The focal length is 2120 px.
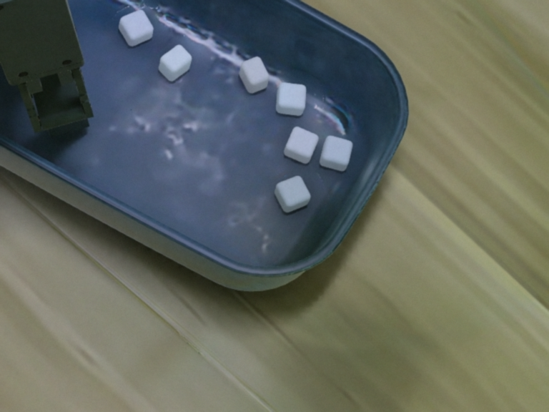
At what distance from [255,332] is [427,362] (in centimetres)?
10.0

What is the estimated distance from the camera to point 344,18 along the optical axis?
128.6cm

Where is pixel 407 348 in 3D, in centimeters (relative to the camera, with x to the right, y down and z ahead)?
(7.6, 8.1, 120.8)

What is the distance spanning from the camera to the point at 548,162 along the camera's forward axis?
1.27 metres

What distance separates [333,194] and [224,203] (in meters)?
0.06

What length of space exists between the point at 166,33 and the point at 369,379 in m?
0.24

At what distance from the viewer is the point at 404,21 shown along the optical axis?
1.29 m

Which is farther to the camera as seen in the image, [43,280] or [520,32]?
[520,32]

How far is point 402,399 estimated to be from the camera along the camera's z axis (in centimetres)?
119.6

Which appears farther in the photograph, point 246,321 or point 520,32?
point 520,32

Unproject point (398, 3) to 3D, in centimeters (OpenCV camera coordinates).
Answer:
(7.6, -12.4, 129.6)

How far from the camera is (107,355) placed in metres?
1.18

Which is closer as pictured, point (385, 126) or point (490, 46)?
point (385, 126)

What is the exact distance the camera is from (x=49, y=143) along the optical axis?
121.9 cm

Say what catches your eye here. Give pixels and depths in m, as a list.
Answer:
- white sugar cube (299, 139): 1.231 m

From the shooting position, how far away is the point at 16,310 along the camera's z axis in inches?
46.46

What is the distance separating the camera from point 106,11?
1258mm

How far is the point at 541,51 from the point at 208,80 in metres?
0.21
